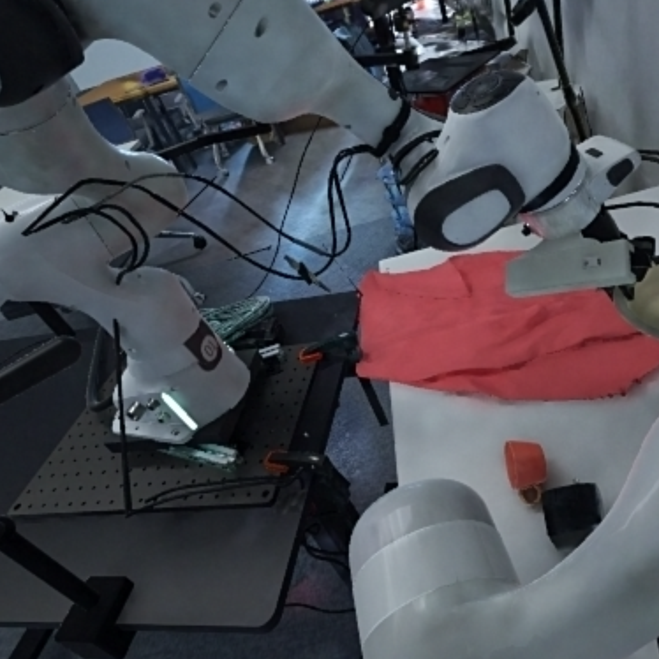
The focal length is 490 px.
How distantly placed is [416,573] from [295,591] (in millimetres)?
1315

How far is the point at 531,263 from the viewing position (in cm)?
48.9

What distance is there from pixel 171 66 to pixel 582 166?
372 millimetres

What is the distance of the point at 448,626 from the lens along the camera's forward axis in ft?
0.809

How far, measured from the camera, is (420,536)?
0.280 m

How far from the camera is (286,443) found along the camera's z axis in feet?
2.616

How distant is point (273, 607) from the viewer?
643mm

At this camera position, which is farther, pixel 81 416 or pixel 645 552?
pixel 81 416

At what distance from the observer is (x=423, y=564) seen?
27.0 cm

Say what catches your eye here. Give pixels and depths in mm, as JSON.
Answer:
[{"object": "orange cup", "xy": [524, 453], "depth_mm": 607}]

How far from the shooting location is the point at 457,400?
2.511 feet

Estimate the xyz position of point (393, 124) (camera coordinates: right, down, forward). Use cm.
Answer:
(6.9, -22.0, 49.7)

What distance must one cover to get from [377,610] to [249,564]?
0.461 metres

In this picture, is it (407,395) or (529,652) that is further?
(407,395)

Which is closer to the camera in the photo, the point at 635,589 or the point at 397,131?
the point at 635,589

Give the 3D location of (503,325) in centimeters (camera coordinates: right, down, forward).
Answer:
(29.7, -0.9, 80.8)

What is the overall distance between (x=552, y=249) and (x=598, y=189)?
0.075m

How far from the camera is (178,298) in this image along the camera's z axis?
741mm
